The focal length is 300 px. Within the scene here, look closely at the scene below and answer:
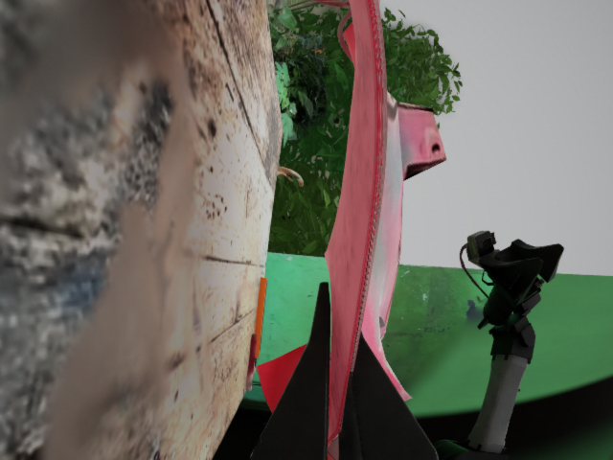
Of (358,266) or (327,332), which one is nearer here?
(358,266)

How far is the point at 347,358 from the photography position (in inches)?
3.24

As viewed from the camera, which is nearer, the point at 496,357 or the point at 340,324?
the point at 340,324

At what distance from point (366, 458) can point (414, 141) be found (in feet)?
0.802

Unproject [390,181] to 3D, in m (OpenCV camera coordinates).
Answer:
(0.065, -0.037, 0.222)

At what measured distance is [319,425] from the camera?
0.229 ft

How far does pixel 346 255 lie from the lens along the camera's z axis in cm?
8.5

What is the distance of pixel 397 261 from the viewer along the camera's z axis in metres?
0.250

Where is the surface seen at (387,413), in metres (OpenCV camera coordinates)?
(0.023, 0.052, 0.071)

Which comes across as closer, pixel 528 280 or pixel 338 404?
pixel 338 404

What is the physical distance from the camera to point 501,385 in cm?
39.4

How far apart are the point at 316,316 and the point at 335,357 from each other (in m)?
0.017

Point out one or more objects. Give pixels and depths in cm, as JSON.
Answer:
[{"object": "thin red strip", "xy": [250, 364], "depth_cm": 41.1}, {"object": "red plastic fairing", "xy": [371, 187], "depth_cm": 5.7}, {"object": "orange black flat bar", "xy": [259, 311], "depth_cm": 46.5}]

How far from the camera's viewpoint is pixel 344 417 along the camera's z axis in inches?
3.70

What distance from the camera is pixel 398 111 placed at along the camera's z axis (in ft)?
0.783

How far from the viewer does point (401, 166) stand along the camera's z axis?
9.74 inches

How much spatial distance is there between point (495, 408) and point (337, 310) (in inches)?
19.94

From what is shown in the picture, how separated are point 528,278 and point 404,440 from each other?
0.405 metres
